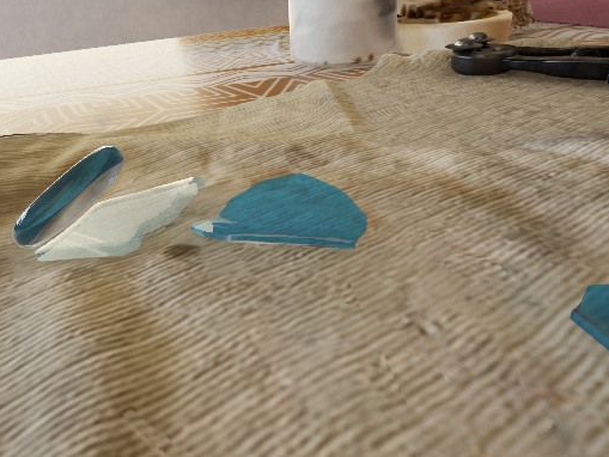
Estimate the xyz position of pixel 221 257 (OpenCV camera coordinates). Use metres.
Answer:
(-0.025, 0.007, 0.115)

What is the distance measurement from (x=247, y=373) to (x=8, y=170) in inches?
5.48

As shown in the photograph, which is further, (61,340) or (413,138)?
(413,138)

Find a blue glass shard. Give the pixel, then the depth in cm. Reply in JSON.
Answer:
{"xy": [318, 213], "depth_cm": 12.7}

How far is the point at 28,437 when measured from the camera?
7.0cm

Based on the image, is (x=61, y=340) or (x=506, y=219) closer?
(x=61, y=340)

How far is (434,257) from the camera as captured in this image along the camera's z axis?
4.57 inches

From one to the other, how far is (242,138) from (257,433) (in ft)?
0.463

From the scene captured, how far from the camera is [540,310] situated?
10.2cm

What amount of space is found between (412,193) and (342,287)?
0.054 meters

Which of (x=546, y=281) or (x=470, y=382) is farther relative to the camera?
(x=546, y=281)

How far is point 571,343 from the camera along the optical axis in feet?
0.308

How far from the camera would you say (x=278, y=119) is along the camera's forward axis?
0.219m

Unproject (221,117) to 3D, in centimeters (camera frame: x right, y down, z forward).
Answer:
(-5.2, -6.6, 22.9)

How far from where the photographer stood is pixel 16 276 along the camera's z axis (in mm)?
107

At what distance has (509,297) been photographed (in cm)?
10.5

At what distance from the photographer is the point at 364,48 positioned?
13.11 inches

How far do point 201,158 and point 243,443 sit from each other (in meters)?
0.126
